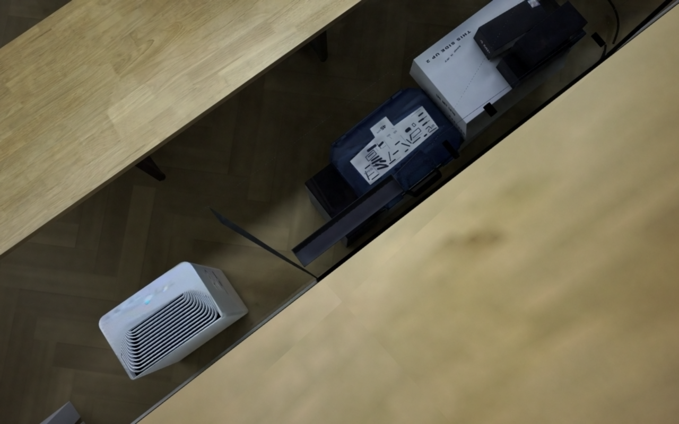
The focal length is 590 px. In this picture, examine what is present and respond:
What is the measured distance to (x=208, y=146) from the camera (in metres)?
2.383

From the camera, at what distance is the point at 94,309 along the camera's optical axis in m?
2.294

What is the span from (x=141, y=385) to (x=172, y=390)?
0.391 feet

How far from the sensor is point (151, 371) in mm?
1880

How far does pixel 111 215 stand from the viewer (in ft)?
7.694

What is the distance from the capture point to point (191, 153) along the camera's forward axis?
7.805ft

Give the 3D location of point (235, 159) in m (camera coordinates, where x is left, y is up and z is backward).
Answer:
(0.416, 0.210, -2.375)

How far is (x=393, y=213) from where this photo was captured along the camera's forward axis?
234.3cm

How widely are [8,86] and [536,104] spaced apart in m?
1.891

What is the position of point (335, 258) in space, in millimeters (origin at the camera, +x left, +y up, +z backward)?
(16, -184, -2319)

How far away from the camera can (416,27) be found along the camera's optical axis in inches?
96.49

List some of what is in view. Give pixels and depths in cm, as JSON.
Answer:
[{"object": "air cleaner", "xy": [182, 297], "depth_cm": 180.9}, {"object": "black box", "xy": [569, 27], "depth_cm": 171.1}]

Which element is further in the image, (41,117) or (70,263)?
(70,263)

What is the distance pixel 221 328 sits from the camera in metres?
2.155

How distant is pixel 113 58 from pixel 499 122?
1.470 m

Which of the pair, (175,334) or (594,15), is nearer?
(175,334)

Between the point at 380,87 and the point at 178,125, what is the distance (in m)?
0.998

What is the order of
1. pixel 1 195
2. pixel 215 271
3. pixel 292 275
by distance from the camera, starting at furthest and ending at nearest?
1. pixel 292 275
2. pixel 215 271
3. pixel 1 195
